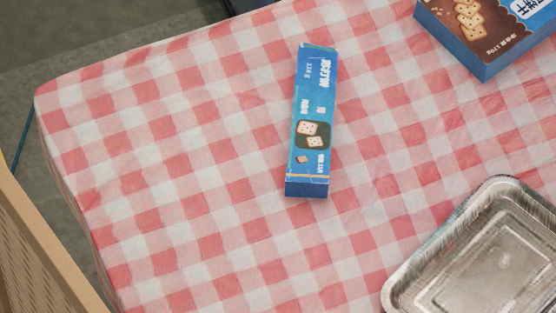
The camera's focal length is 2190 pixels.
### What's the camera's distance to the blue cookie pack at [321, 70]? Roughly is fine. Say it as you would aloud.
Two hundred eighty-seven centimetres

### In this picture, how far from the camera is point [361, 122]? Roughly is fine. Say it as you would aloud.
Two hundred eighty-nine centimetres

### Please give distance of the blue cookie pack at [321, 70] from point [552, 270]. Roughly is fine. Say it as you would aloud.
Forty centimetres

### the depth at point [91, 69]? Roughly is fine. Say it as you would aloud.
Two hundred ninety-two centimetres

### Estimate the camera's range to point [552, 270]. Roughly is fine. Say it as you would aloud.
Two hundred seventy-nine centimetres

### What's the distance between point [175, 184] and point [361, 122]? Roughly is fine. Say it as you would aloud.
Twenty-six centimetres

